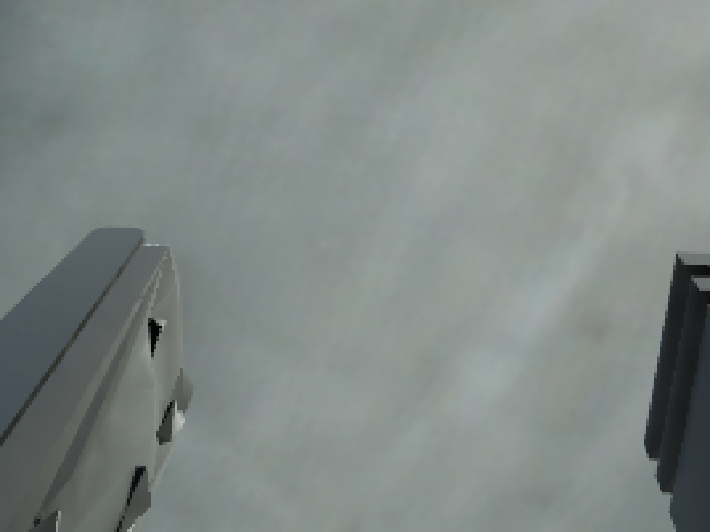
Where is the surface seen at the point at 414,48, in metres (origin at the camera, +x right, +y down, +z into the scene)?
(0.010, -0.036, 0.153)

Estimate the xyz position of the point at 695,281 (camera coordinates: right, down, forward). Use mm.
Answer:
(22, 1, 59)

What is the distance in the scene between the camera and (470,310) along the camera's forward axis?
0.499ft

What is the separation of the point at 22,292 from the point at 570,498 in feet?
0.312

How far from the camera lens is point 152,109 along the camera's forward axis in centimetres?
15.2

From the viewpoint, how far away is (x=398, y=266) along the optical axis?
152mm

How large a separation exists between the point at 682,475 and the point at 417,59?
0.344 ft

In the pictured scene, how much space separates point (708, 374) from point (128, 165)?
11.5 cm

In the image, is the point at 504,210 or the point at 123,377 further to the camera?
the point at 504,210

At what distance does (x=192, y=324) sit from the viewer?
0.496ft

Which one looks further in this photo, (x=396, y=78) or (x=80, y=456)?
(x=396, y=78)

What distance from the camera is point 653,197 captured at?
153mm

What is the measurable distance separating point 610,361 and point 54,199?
94 mm

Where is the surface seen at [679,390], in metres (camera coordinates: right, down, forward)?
(0.022, 0.008, 0.061)

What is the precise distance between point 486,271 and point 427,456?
0.105 ft

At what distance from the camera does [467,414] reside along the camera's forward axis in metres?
0.152

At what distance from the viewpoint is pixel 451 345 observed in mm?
152

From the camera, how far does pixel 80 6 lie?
0.499ft

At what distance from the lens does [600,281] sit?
15.2 centimetres

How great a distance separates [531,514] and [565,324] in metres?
0.032

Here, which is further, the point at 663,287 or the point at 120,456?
the point at 663,287
